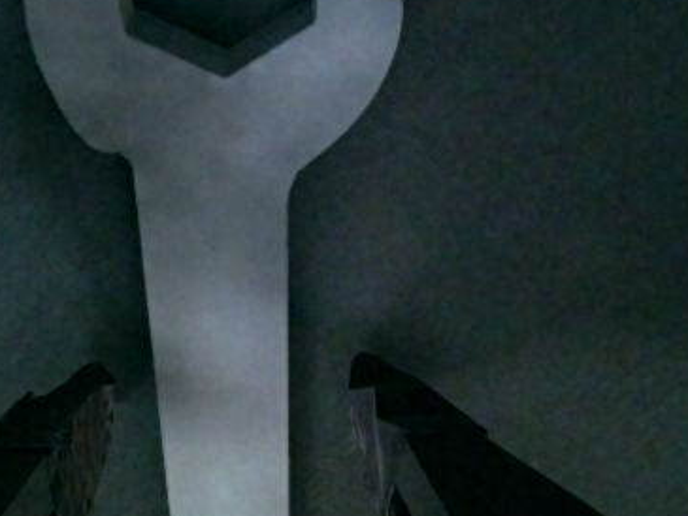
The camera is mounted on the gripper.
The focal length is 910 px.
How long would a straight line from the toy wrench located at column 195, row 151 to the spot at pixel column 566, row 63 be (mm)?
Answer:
Around 52 millimetres.
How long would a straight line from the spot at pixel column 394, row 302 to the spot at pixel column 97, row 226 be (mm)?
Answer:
Around 49 millimetres.
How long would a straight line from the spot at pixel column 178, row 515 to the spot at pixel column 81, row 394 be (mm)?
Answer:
Around 34 millimetres.
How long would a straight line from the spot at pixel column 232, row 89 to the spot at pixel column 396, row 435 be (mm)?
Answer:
Around 51 millimetres.
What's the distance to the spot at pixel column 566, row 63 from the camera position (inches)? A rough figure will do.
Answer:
That's 5 inches.
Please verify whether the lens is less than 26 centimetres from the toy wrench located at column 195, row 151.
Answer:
Yep
